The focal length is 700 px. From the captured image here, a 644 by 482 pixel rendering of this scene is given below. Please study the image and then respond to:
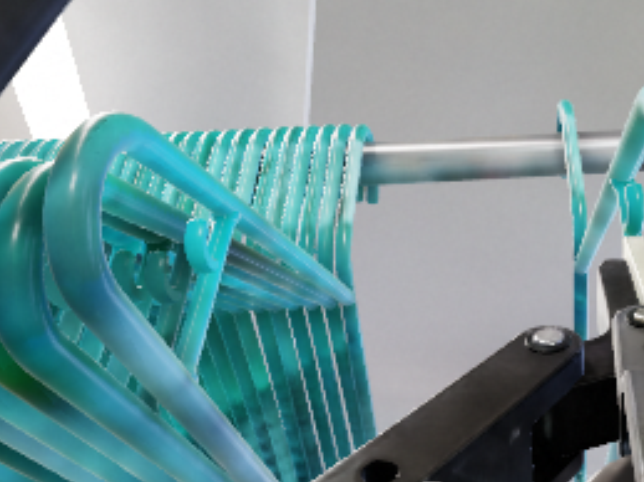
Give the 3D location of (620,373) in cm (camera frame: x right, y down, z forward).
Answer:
(4.5, 2.1, 9.9)

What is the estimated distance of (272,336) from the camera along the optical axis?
0.39m

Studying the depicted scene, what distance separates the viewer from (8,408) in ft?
0.57

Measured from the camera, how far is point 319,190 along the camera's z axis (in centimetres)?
37.9

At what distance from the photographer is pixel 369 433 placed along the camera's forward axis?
41.0 cm

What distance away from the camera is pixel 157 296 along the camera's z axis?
0.20m

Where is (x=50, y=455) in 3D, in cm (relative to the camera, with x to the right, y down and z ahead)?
(-6.0, 5.2, 20.0)

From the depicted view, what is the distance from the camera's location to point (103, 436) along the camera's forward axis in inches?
7.39

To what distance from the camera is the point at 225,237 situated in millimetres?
209

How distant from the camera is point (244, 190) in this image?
0.39m

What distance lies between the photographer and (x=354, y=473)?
9.1 centimetres
